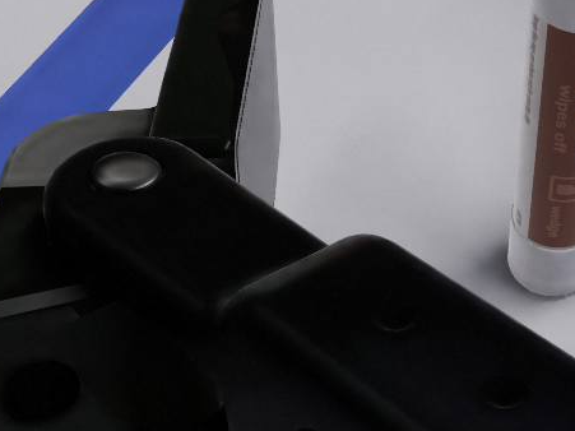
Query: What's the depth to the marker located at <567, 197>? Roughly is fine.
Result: Estimated at 0.30m.
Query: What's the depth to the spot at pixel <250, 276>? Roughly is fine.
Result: Estimated at 0.10m.
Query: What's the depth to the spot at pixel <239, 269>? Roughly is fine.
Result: Estimated at 0.10m.
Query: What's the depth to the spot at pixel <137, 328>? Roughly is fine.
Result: Estimated at 0.12m.
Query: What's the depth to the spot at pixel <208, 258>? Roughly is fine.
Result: Estimated at 0.11m.
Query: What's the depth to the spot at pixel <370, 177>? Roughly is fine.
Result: Estimated at 0.35m.
